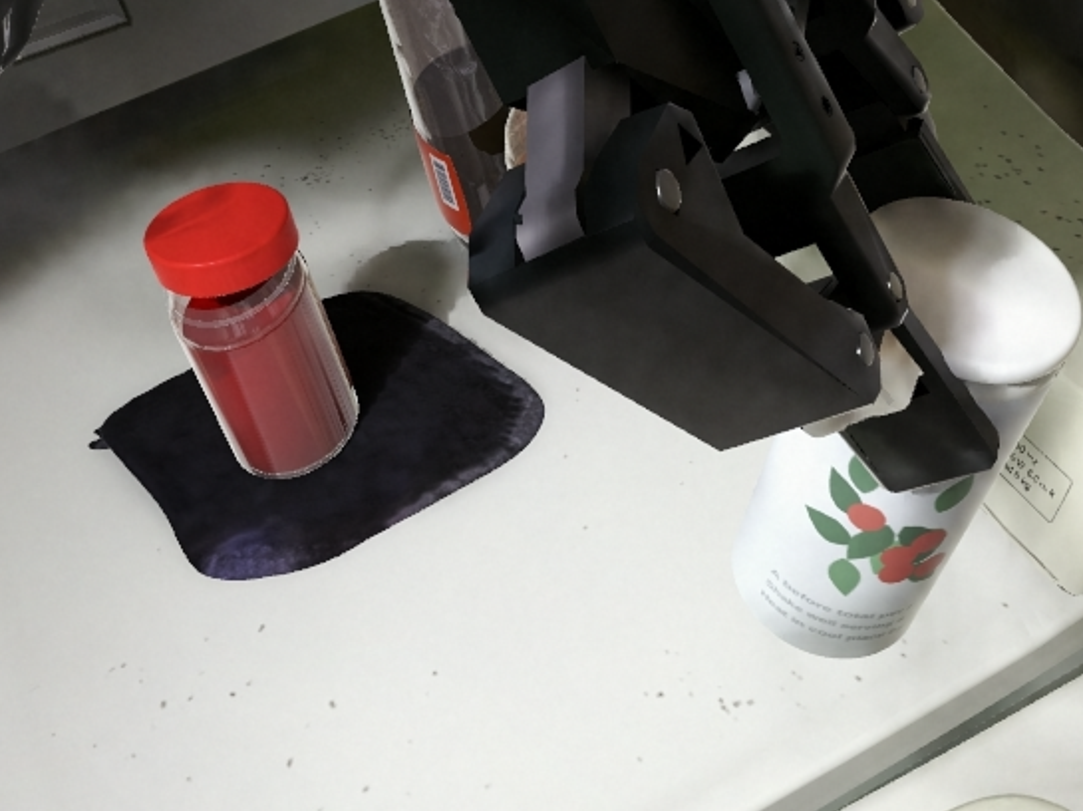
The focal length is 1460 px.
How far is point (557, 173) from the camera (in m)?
0.175
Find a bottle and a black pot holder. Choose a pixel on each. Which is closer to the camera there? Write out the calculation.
Bottle: at (289, 348), depth ~ 65.2 cm
Black pot holder: at (475, 406), depth ~ 72.0 cm
Depths: 65.2 < 72.0
Closer to the camera: bottle
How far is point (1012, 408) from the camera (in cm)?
24.4
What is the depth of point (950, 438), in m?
0.239
